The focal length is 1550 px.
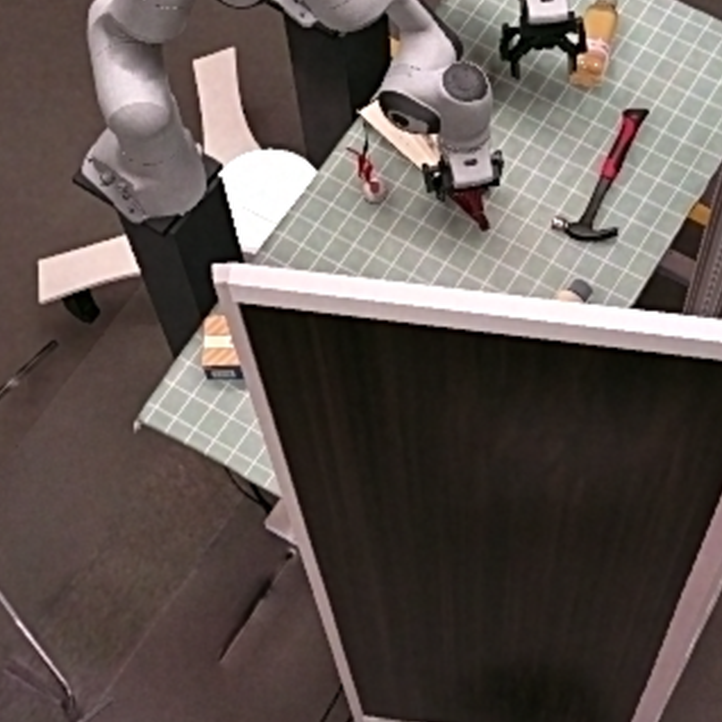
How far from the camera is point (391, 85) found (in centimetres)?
242.4

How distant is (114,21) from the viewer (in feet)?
7.658

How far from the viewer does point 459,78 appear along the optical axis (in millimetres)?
2378

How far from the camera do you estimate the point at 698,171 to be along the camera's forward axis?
8.801 ft

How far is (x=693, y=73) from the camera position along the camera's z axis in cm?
277.3

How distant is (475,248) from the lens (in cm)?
264.3

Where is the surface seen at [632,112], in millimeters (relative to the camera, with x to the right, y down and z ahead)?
(474, -434, 2717)

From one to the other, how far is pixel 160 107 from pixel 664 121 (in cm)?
91.6

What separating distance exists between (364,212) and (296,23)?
45.9cm

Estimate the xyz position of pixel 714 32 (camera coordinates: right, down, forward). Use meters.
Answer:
(0.638, -0.592, 2.809)

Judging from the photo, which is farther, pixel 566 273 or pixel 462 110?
pixel 566 273

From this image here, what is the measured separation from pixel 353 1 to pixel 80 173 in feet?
2.363

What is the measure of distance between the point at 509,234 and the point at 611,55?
16.39 inches

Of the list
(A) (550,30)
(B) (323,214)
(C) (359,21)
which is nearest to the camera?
(C) (359,21)

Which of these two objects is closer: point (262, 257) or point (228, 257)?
point (262, 257)

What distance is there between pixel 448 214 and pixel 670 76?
0.487 m

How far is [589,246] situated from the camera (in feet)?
8.637

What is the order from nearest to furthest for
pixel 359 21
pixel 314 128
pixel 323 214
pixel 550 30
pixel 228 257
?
pixel 359 21 < pixel 550 30 < pixel 323 214 < pixel 228 257 < pixel 314 128

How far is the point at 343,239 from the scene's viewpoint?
2.668 m

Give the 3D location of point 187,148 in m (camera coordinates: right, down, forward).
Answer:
(-0.291, -0.356, 2.626)

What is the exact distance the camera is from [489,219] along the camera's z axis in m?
2.668

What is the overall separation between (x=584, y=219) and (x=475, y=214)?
0.607ft

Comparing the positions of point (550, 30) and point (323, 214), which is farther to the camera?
point (323, 214)
